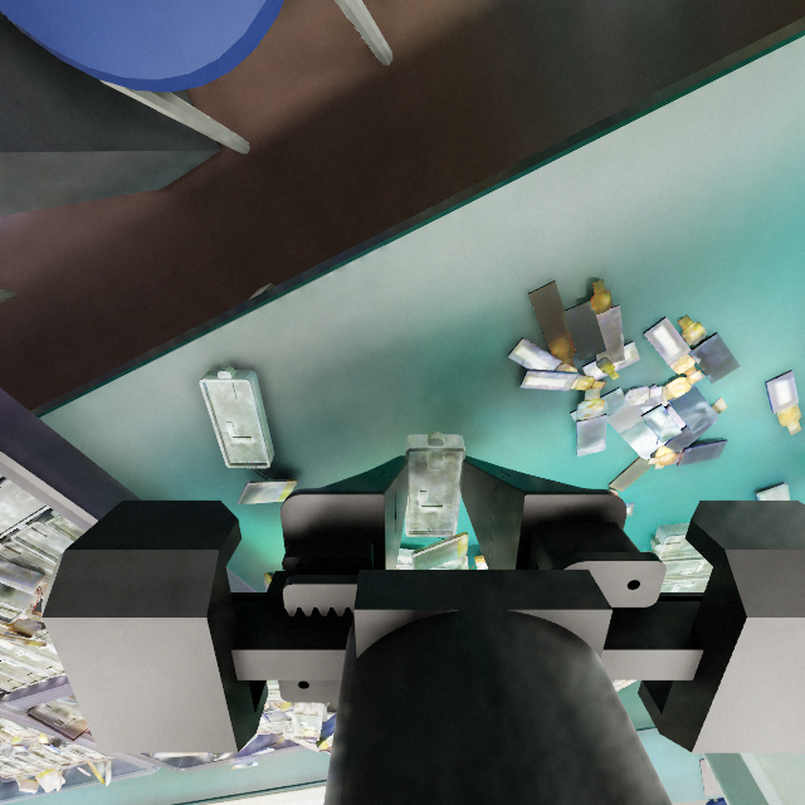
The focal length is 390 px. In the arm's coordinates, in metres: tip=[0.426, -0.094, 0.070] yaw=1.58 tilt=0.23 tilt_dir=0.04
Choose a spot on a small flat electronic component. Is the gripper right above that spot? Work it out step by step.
Small flat electronic component: pixel (610, 404)
Spot straight below the gripper: (428, 411)
Offset right in the image: about 0.098 m
Offset up in the image: about 0.006 m
Image right, in the arm's axes = (cos(yaw), sin(yaw)) = (cos(1.58), sin(1.58)) = (-0.009, 1.000)
Image up, in the arm's axes = (-sin(yaw), cos(yaw)) = (-1.000, -0.009)
Move = offset right * image right + offset up * image up = 0.098 * (-0.009, 1.000) + 0.006 * (-1.000, -0.009) = (-0.007, 0.098) m
Goal = tip + move = (0.426, -0.094) + (-0.007, 0.098) = (0.419, 0.004) m
Length of the move = sqrt((-0.007)^2 + 0.098^2) = 0.098 m
Lined up (within 0.02 m)? 0.098 >= 0.02, so no
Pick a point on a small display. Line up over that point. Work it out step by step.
Small display: pixel (639, 438)
Spot straight below the gripper: (428, 411)
Offset right in the image: about 0.123 m
Offset up in the image: about -0.018 m
Image right, in the arm's axes = (cos(yaw), sin(yaw)) = (cos(1.58), sin(1.58)) = (-0.009, 1.000)
Image up, in the arm's axes = (-sin(yaw), cos(yaw)) = (-1.000, -0.009)
Move = offset right * image right + offset up * image up = 0.123 * (-0.009, 1.000) + (-0.018) * (-1.000, -0.009) = (0.017, 0.123) m
Goal = tip + move = (0.426, -0.094) + (0.017, 0.123) = (0.443, 0.029) m
Length of the move = sqrt(0.017^2 + 0.123^2) = 0.124 m
Already lined up (within 0.02 m)? 0.124 >= 0.02, so no
